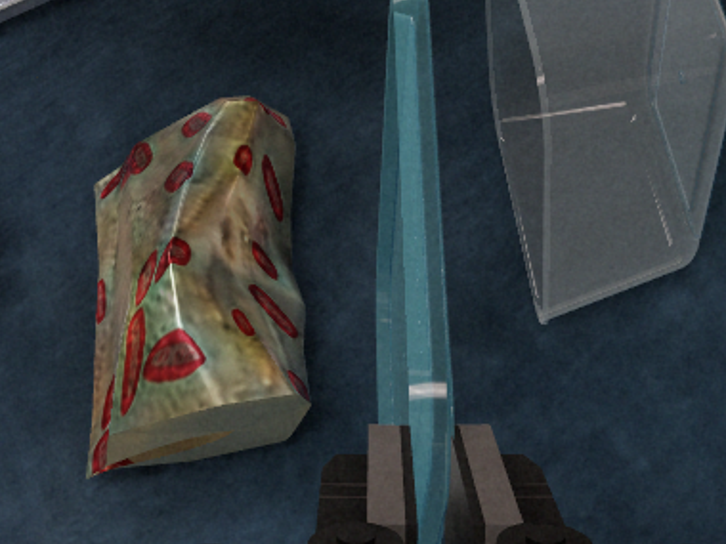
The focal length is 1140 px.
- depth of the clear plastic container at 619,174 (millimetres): 329
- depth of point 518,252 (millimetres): 426
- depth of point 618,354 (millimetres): 396
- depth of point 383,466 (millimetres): 165
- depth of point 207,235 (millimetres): 409
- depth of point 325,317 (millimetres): 436
